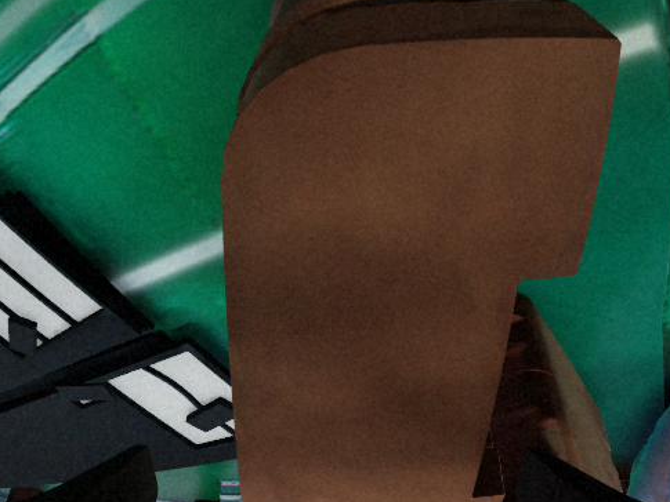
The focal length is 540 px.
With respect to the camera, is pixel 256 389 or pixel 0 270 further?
pixel 0 270

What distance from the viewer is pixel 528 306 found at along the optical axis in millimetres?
247

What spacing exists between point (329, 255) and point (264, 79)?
2.6 cm

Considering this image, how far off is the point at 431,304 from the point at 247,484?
7.8 centimetres

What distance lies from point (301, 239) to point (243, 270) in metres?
0.01

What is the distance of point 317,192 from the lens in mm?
67

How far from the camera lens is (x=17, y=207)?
206 millimetres

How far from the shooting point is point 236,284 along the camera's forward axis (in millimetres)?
78

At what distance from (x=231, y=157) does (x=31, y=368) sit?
28.3cm

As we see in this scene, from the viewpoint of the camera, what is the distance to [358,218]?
7.0 cm

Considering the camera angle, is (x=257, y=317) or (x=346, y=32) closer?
(x=346, y=32)

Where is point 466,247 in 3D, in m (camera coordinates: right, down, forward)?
(0.018, 0.000, 0.073)

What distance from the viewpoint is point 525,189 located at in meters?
0.07

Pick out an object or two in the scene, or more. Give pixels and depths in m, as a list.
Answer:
- wooden block (475, 135): 0.061 m

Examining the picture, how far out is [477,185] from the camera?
0.07 metres

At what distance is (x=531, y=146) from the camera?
0.06 meters

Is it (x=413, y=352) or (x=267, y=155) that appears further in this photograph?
(x=413, y=352)

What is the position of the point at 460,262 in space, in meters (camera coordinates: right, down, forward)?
(0.018, 0.002, 0.075)
